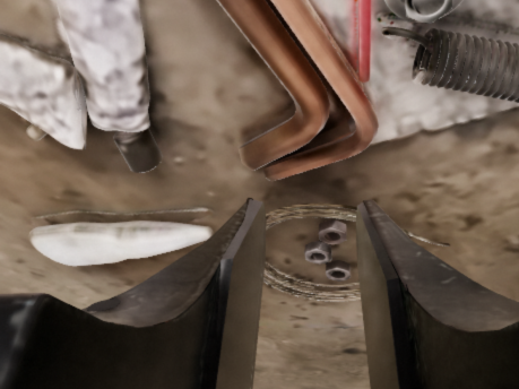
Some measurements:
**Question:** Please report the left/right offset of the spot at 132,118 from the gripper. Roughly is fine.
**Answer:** 6 cm left.

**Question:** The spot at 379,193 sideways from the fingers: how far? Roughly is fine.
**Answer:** 3 cm right.

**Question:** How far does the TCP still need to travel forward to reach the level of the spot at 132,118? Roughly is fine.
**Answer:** Roughly 4 cm.

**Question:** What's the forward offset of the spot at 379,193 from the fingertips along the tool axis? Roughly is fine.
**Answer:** Roughly 4 cm.

